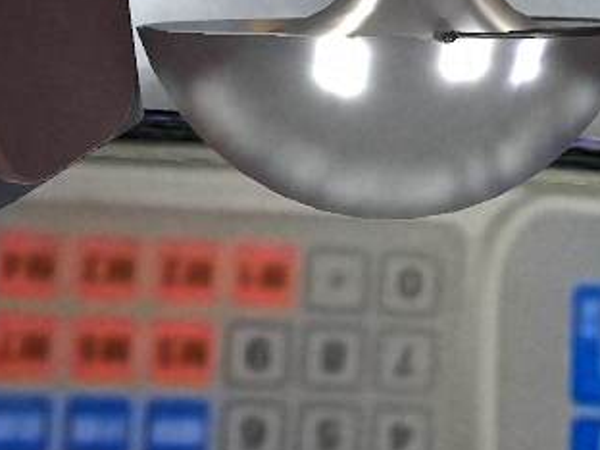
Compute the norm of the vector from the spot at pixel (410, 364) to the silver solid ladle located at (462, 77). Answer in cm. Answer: It comes to 14 centimetres.
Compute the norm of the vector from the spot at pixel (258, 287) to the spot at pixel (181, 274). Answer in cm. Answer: It comes to 2 centimetres.
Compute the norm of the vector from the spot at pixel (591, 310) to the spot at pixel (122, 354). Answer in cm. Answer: It comes to 11 centimetres.
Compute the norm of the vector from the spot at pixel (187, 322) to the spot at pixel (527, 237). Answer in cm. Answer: It comes to 8 centimetres.
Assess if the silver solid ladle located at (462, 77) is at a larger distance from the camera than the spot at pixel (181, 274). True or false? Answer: false
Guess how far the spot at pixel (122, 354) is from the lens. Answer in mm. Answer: It's roughly 239 millimetres from the lens.
